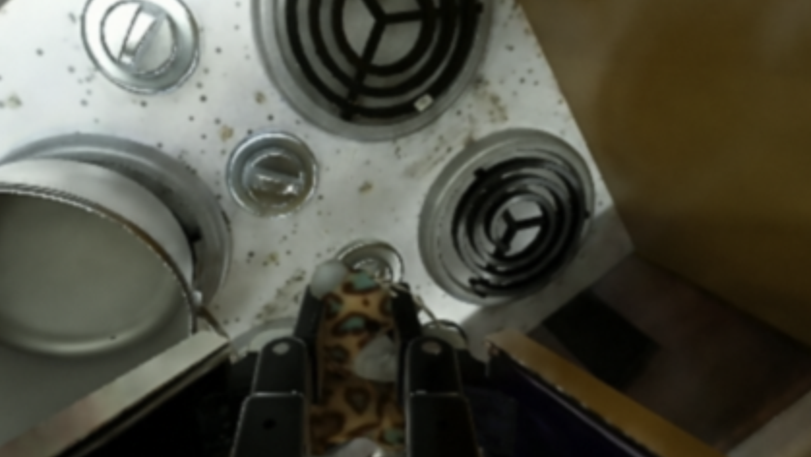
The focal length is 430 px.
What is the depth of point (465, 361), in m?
0.108
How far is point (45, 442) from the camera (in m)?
0.072
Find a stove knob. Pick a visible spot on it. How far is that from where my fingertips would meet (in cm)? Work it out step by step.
Where the fingertips would meet: at (358, 306), depth ≈ 15.2 cm
Stove knob: at (144, 53), depth ≈ 20.5 cm
Forward = object depth - fingertip depth = 20.5 - 15.2 = 5.3 cm
Right of the fingertips ≈ -10.3 cm
Down from the fingertips ≈ -10.8 cm
Straight-line distance = √(forward² + right² + down²) = √(5.3² + (-10.3)² + (-10.8)²) = 15.8 cm
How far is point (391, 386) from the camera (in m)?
0.149
